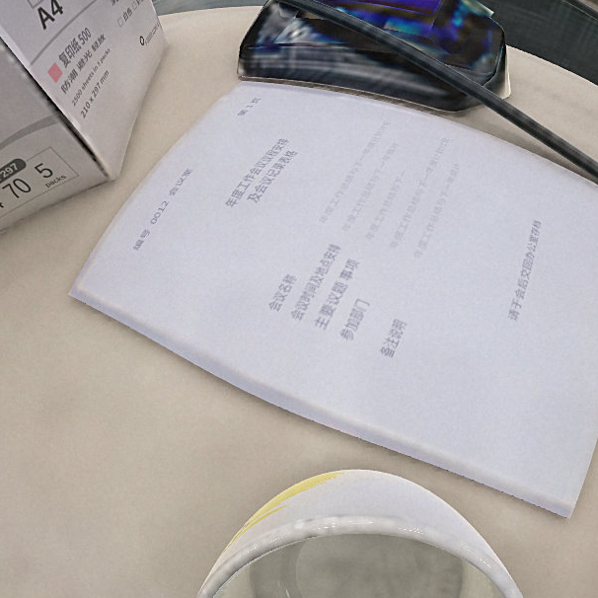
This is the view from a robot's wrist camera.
Input: Range to point (436, 175)?
Output: 19.4 cm
Input: If I'm looking through this camera, how far away is the black cable at (508, 112)?
Output: 19.2 cm
Input: In this picture, how far from the camera is the white paper sheets at (501, 364)?
Output: 14.9 cm
Input: For this image, is point (210, 346) less than 38 cm away from the camera? (Y/N)
Output: Y
Input: distance camera point (380, 258)
Output: 17.9 cm
Input: Is point (540, 411) less than 5 cm out from the lens? (Y/N)
Output: N
